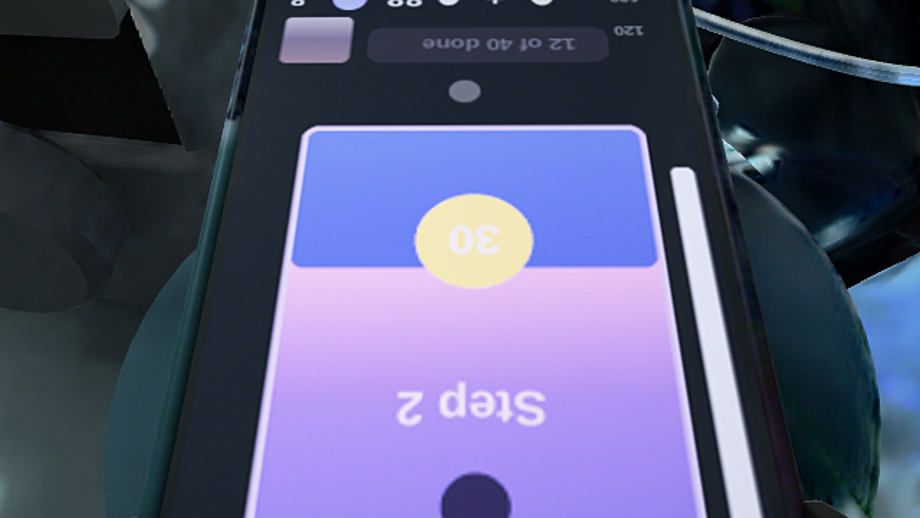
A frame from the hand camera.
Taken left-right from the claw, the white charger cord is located 11.3 cm right.
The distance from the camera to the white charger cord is 23.1 cm.
